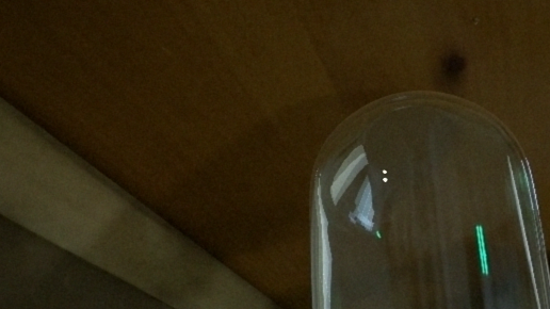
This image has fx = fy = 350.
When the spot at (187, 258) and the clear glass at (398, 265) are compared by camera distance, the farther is the spot at (187, 258).
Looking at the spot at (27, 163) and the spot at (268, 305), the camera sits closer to the spot at (27, 163).
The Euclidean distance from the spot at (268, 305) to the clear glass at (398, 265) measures 26.4 cm.
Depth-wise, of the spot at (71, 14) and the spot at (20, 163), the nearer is the spot at (71, 14).
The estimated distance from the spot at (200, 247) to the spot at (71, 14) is 16.5 cm.
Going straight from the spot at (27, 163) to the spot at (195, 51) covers 10.4 cm.
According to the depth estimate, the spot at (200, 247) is 27.6 cm from the camera.
